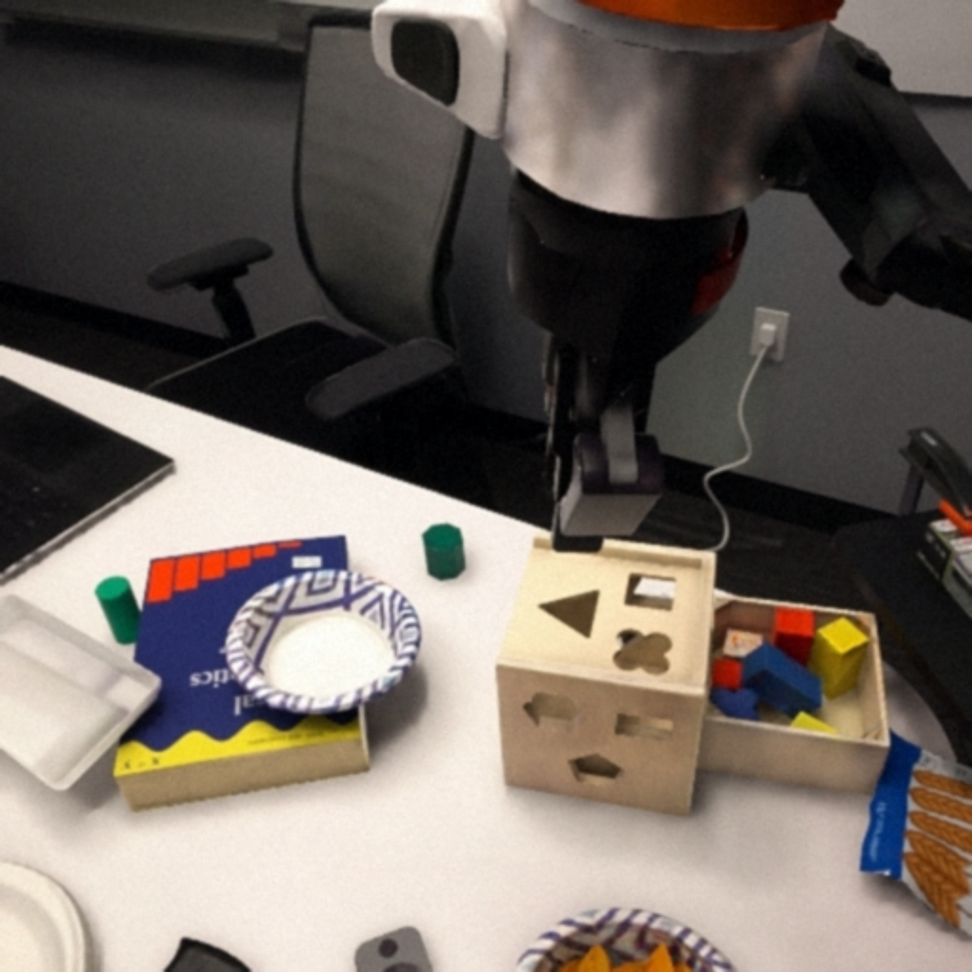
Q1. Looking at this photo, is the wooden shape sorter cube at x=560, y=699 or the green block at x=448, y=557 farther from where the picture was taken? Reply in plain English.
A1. Farther: the green block

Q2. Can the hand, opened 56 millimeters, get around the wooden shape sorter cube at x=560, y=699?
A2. No.

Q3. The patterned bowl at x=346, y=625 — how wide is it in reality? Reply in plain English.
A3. I'd estimate 151 millimeters.

